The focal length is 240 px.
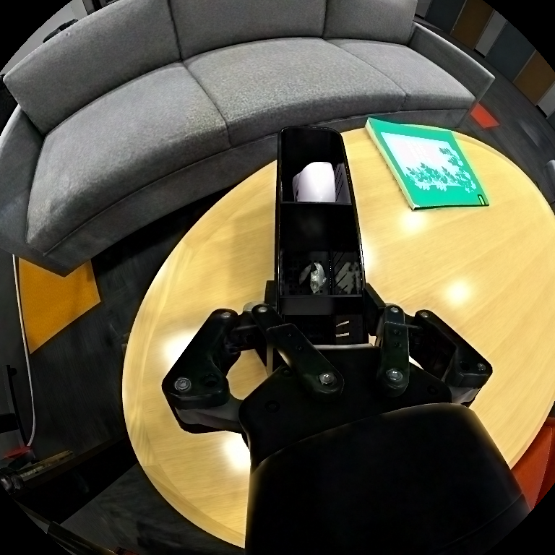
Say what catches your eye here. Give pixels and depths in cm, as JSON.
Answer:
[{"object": "crumpled silvery wrapper", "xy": [316, 282], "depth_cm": 25.0}]

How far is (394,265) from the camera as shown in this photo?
0.943 ft

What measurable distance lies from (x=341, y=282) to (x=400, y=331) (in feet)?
0.383

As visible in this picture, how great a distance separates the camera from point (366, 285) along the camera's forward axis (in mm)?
155

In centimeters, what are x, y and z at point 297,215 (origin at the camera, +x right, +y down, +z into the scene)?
(1.6, -5.1, 19.1)

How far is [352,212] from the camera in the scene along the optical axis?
172mm

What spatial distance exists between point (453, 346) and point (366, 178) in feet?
0.992

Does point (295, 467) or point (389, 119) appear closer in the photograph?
point (295, 467)

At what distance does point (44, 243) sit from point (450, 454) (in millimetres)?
862

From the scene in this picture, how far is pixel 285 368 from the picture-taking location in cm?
8.6

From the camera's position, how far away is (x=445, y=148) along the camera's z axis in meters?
0.356

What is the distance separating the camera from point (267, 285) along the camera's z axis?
0.506ft

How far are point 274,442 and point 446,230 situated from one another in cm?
39.0

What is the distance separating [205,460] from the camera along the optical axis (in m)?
0.212

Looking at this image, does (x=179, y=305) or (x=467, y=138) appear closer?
(x=179, y=305)

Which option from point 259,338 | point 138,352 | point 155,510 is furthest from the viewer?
point 155,510

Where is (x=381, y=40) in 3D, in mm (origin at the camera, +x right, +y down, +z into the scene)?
(612, -1387, 796)

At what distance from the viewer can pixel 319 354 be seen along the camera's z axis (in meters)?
0.083
